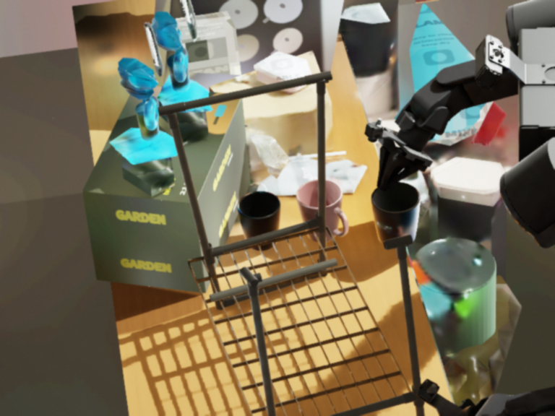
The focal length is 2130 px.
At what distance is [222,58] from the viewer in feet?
14.067

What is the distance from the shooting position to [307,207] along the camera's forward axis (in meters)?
4.009

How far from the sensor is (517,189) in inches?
125.03

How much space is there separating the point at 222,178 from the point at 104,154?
0.751ft

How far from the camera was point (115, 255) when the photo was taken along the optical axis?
398.6 cm

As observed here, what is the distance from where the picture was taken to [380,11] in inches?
178.57

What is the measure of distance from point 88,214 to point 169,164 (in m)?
0.182

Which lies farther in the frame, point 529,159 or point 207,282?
point 207,282

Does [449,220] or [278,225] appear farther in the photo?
[449,220]

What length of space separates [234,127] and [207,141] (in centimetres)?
9.5

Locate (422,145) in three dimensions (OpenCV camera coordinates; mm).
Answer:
(269, -116, 3952)

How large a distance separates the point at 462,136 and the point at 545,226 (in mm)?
1478

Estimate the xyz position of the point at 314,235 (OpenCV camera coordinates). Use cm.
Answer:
(6.9, 5.0, 391.2)

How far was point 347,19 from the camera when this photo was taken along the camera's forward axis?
14.911ft

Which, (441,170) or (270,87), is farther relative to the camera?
(441,170)

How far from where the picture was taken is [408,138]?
12.934 ft

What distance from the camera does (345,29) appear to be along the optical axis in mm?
4604

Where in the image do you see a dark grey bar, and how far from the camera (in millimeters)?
(276, 278), 3799 millimeters
